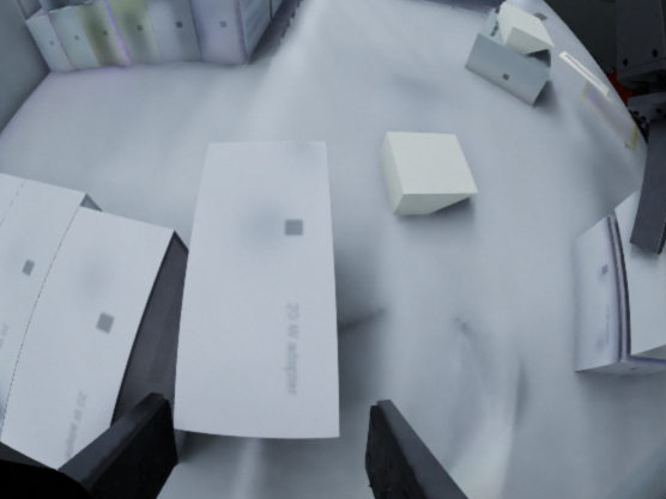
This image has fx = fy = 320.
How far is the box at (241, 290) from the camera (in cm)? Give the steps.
True span ≈ 4.4 cm
Edges: (183, 290), (335, 290)
Span in the image = 335 − 183 = 152 px
Distance from the camera = focal length × true span ÷ span in the image = 320 × 4.4 ÷ 152 = 9.3 cm
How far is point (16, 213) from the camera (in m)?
0.101
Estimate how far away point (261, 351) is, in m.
0.080
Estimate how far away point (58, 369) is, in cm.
7.4
